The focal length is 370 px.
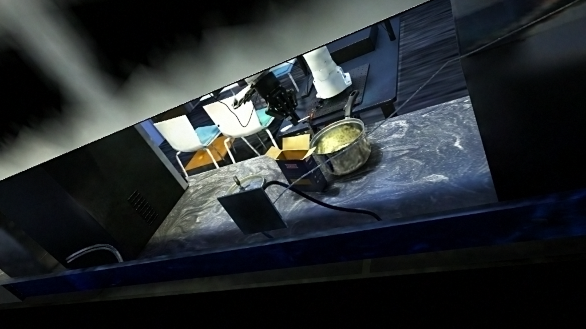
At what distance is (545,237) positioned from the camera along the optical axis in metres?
0.640

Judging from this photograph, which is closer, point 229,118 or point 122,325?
point 122,325

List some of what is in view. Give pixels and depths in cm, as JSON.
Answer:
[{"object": "open food box", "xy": [289, 160], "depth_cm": 104.6}, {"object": "black power cord", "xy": [325, 204], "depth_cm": 86.9}]

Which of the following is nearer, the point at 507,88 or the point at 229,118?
the point at 507,88

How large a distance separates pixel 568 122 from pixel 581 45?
0.123m

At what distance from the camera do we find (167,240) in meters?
1.273

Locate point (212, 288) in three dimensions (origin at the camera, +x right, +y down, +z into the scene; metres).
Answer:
(-0.224, 0.342, 1.021)

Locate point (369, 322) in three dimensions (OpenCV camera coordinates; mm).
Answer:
(189, 388, 906)

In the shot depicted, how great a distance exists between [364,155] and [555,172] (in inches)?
19.64

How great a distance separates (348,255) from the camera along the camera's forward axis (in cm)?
80.1

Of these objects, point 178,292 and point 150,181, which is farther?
point 150,181

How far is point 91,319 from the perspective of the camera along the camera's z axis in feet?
4.472

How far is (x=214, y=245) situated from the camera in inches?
43.89

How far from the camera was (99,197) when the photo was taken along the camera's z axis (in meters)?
1.211

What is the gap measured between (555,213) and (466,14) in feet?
1.276

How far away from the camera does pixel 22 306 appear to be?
1488 mm

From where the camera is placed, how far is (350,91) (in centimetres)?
172.3

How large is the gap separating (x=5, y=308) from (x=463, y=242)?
1.808 meters
